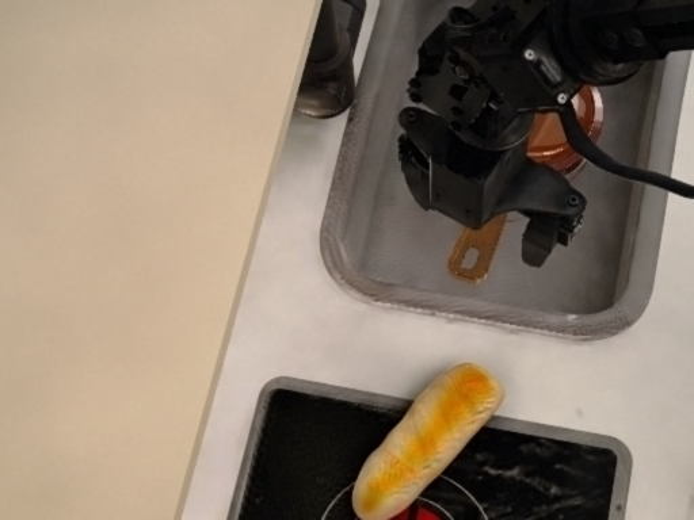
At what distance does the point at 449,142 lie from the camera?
760 millimetres

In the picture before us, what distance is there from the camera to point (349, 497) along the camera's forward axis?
0.85 meters

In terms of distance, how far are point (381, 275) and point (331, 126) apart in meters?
0.09

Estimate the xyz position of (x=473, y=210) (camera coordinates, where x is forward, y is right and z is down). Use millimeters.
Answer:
(774, 58, -23)

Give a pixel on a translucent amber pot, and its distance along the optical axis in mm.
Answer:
(488, 248), 948 mm

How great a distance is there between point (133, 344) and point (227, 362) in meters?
0.46

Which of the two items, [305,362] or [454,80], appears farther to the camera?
[305,362]

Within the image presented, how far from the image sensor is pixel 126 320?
42.6 cm

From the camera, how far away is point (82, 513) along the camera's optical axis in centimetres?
40.5

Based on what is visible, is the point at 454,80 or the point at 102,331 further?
the point at 454,80

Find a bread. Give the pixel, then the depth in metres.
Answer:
(439, 419), 0.836 metres

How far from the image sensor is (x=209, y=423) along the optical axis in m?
0.87

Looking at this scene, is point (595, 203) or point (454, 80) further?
point (595, 203)

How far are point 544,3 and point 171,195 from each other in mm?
252

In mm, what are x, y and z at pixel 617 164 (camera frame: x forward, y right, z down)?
(665, 107, -38)

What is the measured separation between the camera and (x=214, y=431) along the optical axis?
0.87m

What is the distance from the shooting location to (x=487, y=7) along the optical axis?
68.7cm

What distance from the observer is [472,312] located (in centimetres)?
88.6

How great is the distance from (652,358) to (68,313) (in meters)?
0.50
